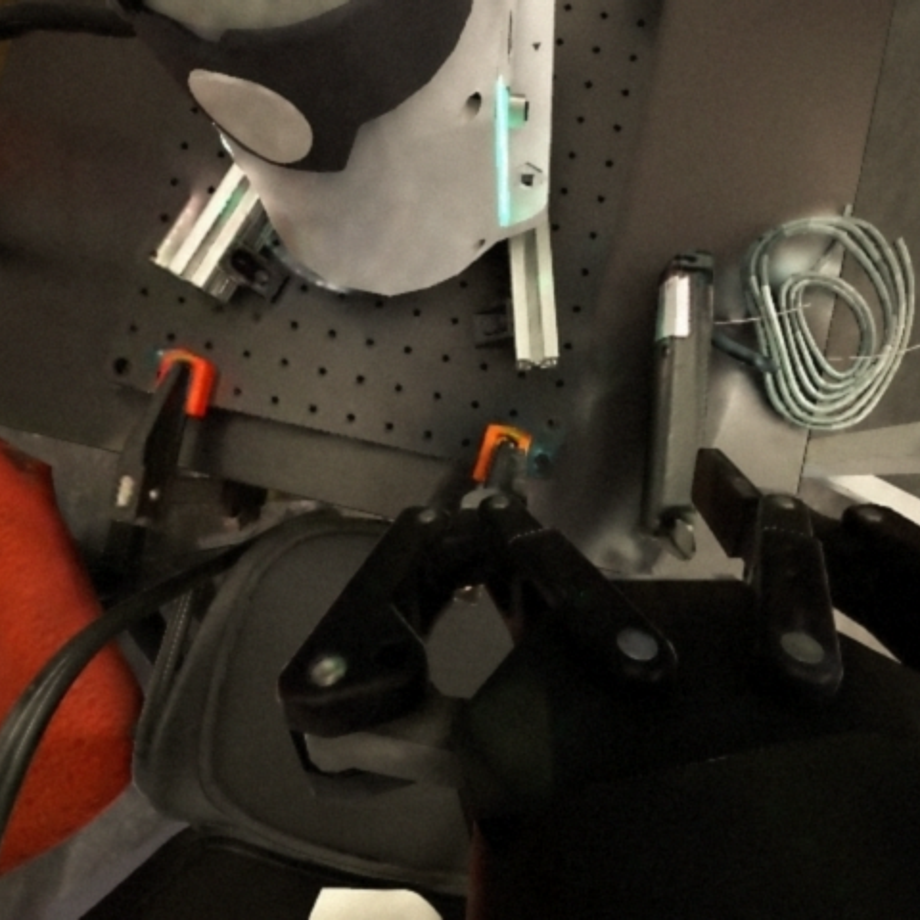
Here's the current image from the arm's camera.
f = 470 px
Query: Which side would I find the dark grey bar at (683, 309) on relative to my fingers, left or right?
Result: right
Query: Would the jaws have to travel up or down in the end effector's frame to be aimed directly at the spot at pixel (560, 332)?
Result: up
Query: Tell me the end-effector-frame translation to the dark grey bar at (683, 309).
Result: right: 6.4 centimetres / up: 3.8 centimetres / forward: 13.6 centimetres
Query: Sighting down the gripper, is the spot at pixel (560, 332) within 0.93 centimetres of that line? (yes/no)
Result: no
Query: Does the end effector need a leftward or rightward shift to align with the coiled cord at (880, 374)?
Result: right
